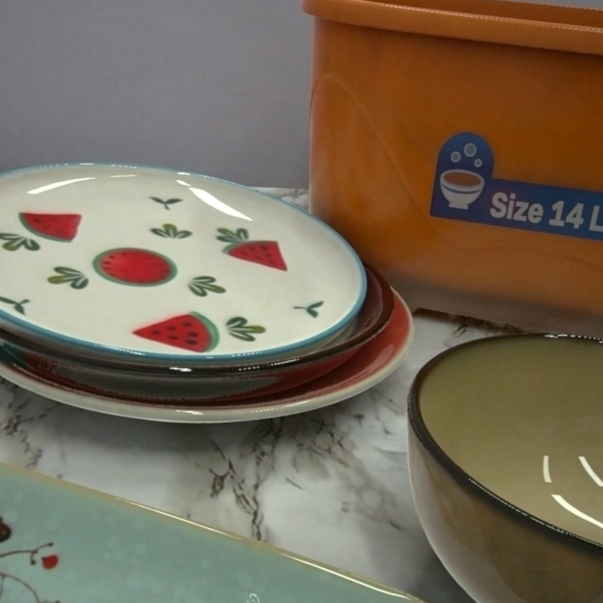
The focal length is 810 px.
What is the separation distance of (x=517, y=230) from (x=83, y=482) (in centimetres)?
25.4

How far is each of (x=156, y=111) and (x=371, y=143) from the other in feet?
1.11

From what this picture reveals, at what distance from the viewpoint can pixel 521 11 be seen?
0.62 meters

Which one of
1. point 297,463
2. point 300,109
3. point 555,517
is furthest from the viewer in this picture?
point 300,109

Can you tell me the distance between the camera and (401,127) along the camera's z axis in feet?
1.38

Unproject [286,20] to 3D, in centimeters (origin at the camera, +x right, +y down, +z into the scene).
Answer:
(-1.3, -24.5, 70.1)

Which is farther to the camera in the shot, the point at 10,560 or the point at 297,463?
the point at 297,463

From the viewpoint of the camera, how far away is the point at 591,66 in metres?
0.38

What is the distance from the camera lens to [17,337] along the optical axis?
0.31m

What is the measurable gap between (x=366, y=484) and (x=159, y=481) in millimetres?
80

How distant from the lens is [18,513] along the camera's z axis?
22.1 cm

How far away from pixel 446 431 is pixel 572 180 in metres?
0.18

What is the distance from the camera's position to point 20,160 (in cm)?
71.7

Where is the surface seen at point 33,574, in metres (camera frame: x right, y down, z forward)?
(-0.071, 0.072, 0.213)

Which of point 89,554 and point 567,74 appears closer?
point 89,554

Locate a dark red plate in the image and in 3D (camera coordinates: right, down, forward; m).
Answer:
(317, 365), at (0.007, 0.026, 0.326)

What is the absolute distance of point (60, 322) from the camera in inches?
13.33

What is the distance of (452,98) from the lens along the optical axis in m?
0.41
